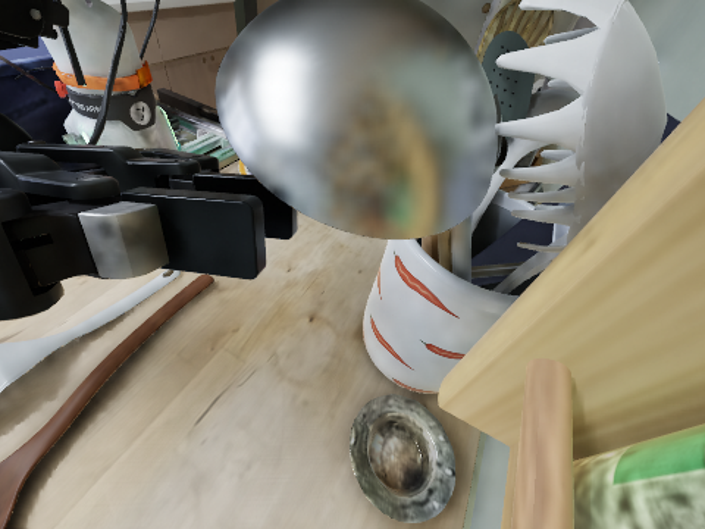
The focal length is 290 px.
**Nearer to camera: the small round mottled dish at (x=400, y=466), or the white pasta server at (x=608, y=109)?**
white pasta server

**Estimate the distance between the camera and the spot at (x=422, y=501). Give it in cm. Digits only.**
24.0

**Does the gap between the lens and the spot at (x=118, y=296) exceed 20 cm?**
yes

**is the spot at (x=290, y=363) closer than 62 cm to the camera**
yes

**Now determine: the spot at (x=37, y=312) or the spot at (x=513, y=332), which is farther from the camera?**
spot at (x=513, y=332)

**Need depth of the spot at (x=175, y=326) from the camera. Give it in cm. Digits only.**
32.2

